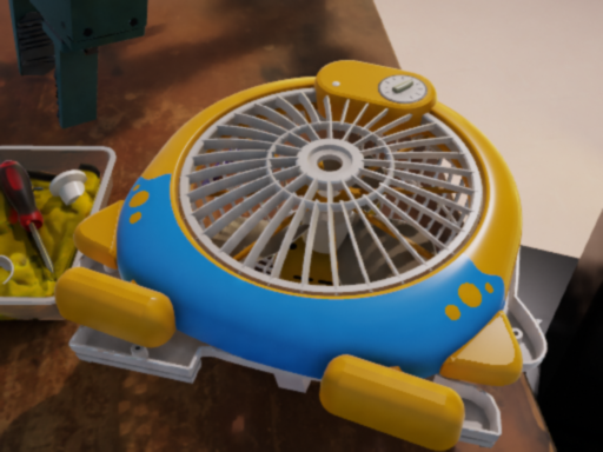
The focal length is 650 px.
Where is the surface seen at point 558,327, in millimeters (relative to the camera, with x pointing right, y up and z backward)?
(315, -125, -798)

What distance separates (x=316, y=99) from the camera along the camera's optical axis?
1.551 ft

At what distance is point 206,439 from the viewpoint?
1.356 feet

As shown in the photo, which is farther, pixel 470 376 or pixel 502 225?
pixel 502 225

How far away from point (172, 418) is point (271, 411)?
0.064 m

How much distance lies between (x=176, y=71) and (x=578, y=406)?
1.962 feet

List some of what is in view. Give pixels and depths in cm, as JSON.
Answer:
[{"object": "white plastic cap", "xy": [61, 183], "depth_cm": 52.4}]

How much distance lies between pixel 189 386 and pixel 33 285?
138 millimetres

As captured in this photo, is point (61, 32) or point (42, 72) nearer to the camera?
point (61, 32)

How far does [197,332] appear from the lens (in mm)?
348

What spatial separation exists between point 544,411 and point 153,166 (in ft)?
1.990

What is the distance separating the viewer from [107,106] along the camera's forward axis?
66.0 centimetres

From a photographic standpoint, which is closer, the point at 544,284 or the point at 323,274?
the point at 323,274

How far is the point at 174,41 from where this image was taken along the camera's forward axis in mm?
745

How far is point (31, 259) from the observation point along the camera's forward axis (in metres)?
0.496

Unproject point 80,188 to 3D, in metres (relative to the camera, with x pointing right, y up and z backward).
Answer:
(-0.179, 0.030, -0.527)

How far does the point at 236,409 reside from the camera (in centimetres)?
42.8

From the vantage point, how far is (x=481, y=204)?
0.391 metres
